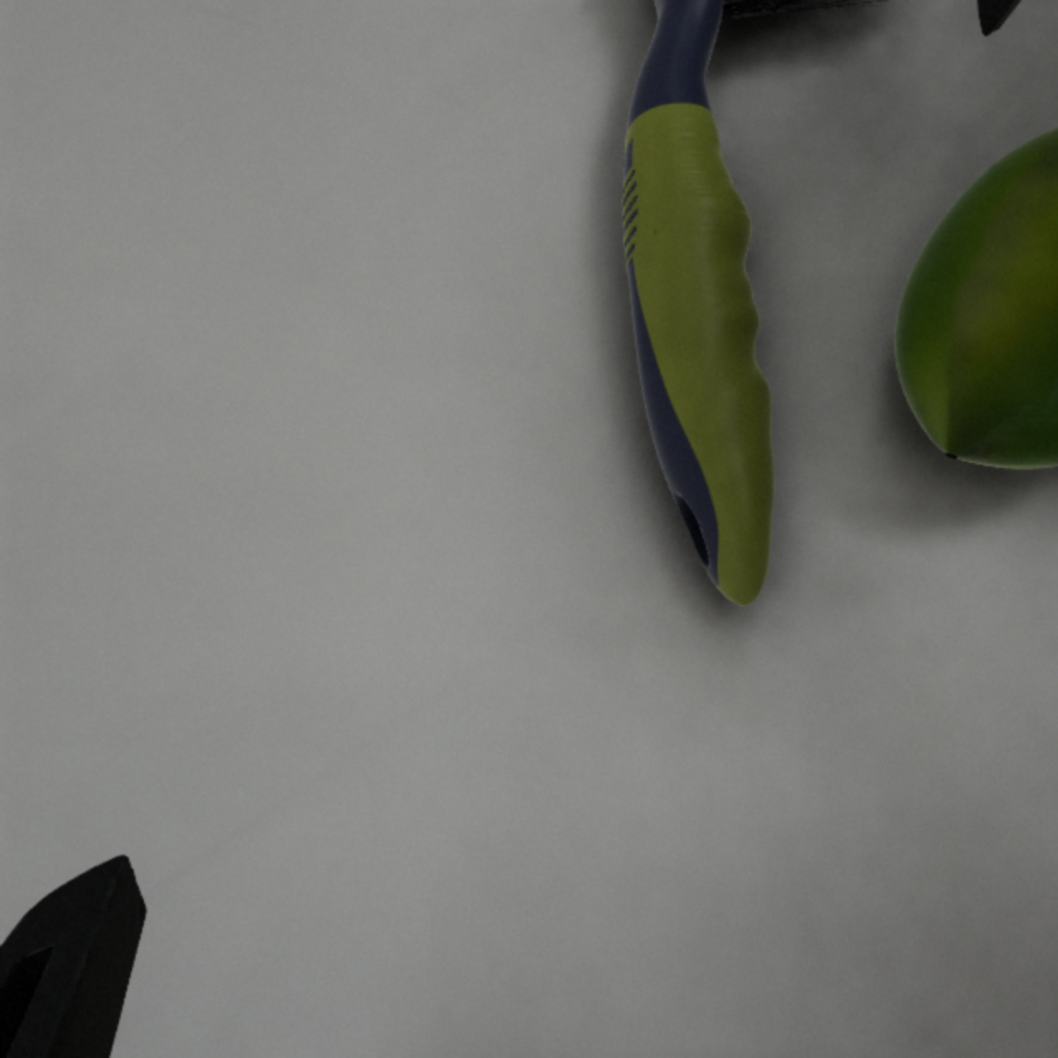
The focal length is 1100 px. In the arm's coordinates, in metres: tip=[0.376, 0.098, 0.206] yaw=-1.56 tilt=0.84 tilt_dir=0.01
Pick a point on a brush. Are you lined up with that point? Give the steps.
Brush: pixel (701, 445)
Going straight down, the gripper lands at: (571, 816)
Gap right in the image ≈ 0.028 m
Gap up in the image ≈ 0.080 m
Image right, in the arm's axes = (cos(yaw), sin(yaw)) = (cos(-1.56), sin(-1.56)) = (0.011, -1.000)
Image up, in the arm's axes = (-sin(yaw), cos(yaw)) = (1.000, 0.011)
Move = gap right * image right + gap up * image up = 0.028 * (0.011, -1.000) + 0.080 * (1.000, 0.011) = (0.080, -0.027) m
New position = tip + move = (0.376, 0.098) + (0.080, -0.027) = (0.456, 0.071) m
Distance to move = sqrt(0.080^2 + (-0.027)^2) = 0.084 m
Lined up (within 0.02 m)? 0.084 >= 0.02, so no
